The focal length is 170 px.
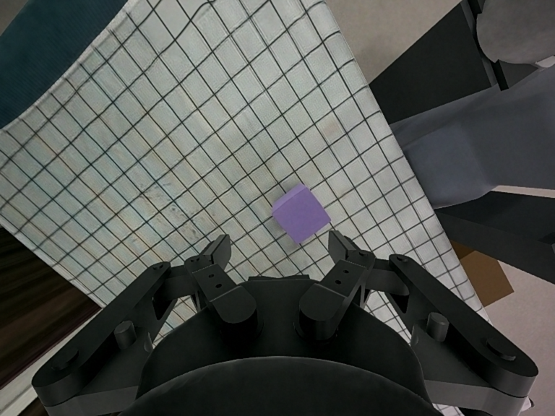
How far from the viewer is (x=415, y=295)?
0.07m

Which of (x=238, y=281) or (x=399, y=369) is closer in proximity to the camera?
(x=399, y=369)

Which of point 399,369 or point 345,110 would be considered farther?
point 345,110

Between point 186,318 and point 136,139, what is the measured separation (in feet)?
1.31

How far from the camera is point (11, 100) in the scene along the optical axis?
0.29 meters

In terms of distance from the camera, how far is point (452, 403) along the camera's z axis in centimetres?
4.8

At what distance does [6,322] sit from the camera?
0.34 meters

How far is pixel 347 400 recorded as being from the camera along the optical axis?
2.1 cm

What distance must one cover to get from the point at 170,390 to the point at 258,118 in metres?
0.33

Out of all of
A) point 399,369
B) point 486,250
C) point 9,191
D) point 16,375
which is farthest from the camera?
point 486,250

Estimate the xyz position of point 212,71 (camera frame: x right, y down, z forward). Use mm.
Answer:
(-106, -224, 275)

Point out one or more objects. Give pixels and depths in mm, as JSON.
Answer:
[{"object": "purple cube", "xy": [299, 210], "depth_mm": 262}]

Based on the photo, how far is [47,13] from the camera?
25.8 centimetres

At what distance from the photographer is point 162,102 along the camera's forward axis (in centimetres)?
28.7

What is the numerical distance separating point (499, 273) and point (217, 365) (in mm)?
1641

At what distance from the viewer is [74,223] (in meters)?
0.34

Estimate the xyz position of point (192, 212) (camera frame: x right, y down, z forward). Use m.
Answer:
(-0.170, 0.009, 0.335)

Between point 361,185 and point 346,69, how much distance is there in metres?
0.20
